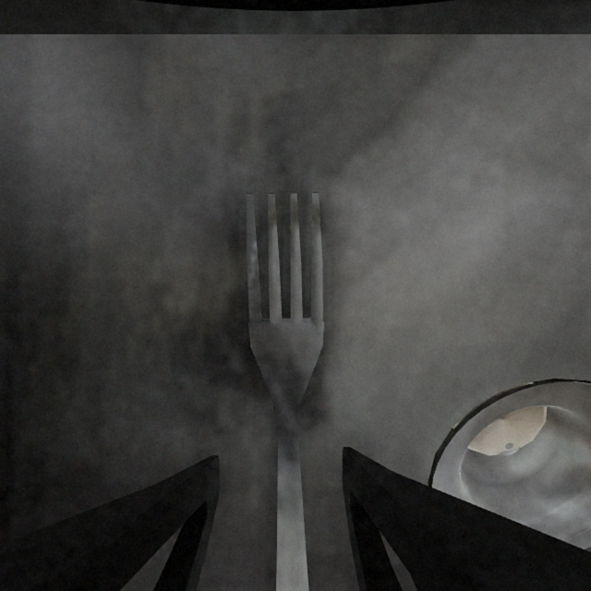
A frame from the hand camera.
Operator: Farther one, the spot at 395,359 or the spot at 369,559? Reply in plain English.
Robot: the spot at 395,359
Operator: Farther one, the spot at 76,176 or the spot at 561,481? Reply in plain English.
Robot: the spot at 561,481
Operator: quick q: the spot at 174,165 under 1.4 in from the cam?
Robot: Nope.
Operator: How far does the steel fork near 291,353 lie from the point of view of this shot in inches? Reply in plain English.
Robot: Looks like 3.9 in.
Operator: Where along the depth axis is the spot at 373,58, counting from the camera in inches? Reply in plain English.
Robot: Roughly 3.4 in from the viewpoint.
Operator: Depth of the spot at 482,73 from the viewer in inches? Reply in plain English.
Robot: 3.4 in.
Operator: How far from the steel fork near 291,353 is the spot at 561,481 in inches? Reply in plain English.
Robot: Just about 6.1 in.
